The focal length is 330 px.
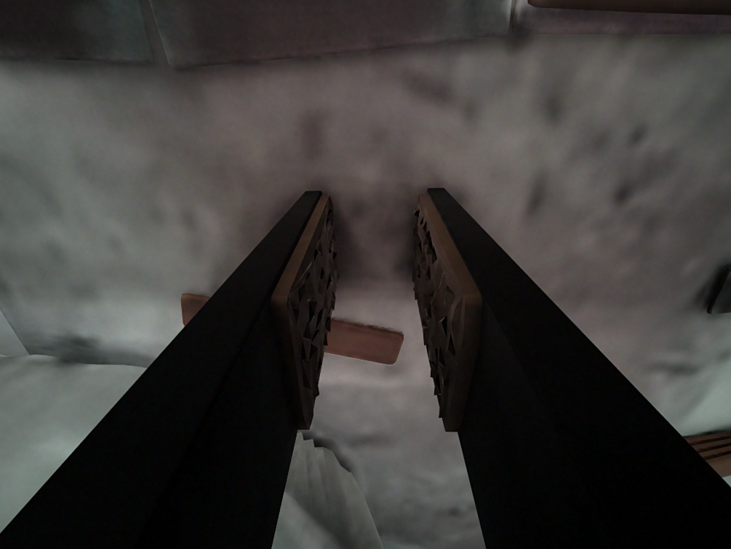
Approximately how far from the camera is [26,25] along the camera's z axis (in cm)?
6.2

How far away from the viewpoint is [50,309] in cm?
9.7

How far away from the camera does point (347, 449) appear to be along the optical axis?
0.419 feet

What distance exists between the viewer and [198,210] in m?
0.080

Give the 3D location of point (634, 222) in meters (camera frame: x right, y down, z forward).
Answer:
(0.065, -0.013, 0.080)

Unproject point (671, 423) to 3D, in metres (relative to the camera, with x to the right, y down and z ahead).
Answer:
(0.107, 0.052, 0.115)

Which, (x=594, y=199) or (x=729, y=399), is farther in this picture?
(x=729, y=399)

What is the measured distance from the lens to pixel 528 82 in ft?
0.215

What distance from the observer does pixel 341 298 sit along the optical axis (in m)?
0.092

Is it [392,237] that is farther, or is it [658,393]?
[658,393]

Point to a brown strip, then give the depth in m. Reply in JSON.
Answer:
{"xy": [342, 331], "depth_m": 0.096}

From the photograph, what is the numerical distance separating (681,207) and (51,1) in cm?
13.8

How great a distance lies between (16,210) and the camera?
0.267 ft

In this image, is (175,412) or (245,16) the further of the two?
(245,16)

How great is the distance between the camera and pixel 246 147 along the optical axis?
73mm

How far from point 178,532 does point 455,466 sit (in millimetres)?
135

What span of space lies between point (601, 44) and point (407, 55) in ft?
0.120
